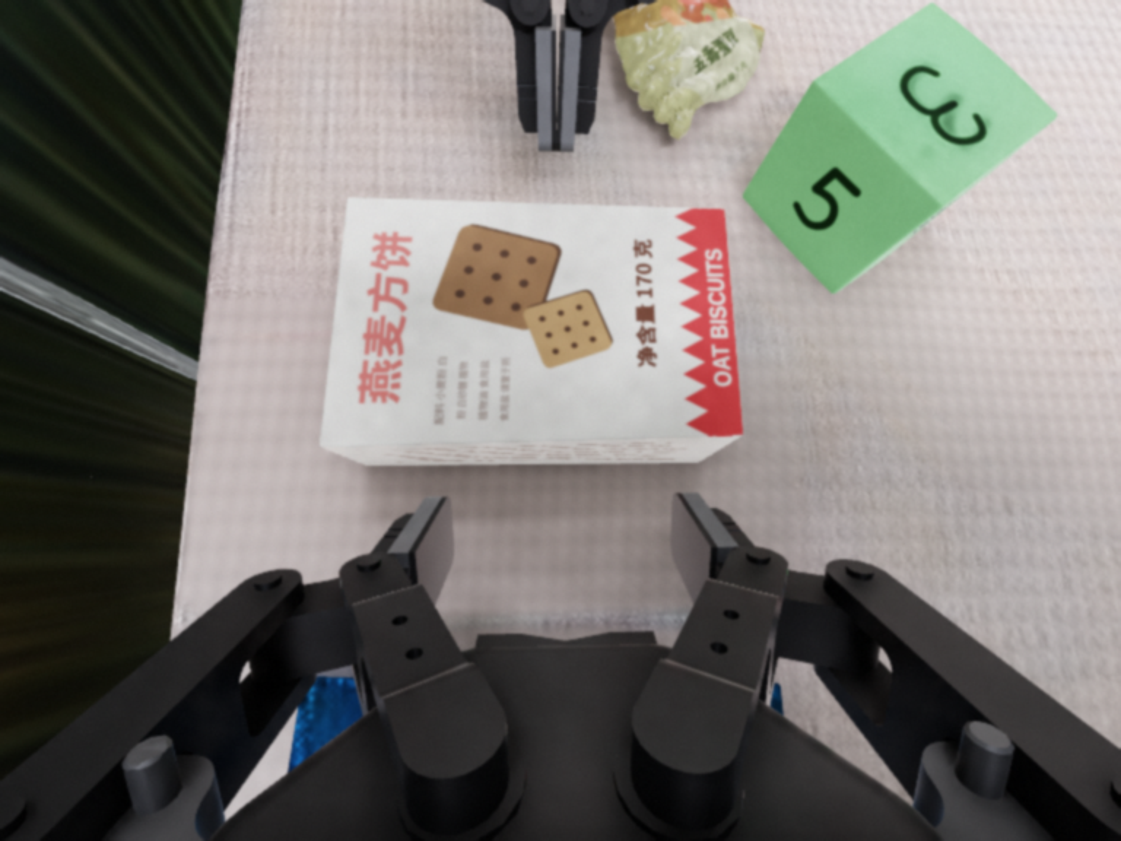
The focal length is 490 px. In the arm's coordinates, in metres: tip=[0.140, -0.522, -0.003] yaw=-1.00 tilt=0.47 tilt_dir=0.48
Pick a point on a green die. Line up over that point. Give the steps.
Green die: pixel (942, 89)
Spot straight below the gripper: (555, 526)
Gap right in the picture ≈ 0.149 m
Gap up in the picture ≈ 0.160 m
Picture right, in the arm's axes = (cos(yaw), sin(yaw)) = (cos(-1.00), sin(-1.00)) = (0.540, -0.841)
Picture up, in the arm's axes = (-sin(yaw), cos(yaw)) = (0.841, 0.540)
Move = gap right × picture right + gap up × picture up = 0.149 × (0.540, -0.841) + 0.160 × (0.841, 0.540) = (0.215, -0.039) m
Goal = tip + move = (0.140, -0.522) + (0.215, -0.039) = (0.355, -0.561) m
Distance to move = √(0.215² + (-0.039)²) = 0.219 m
Lined up before moving (within 0.02 m)? 0.219 ≥ 0.02, so no
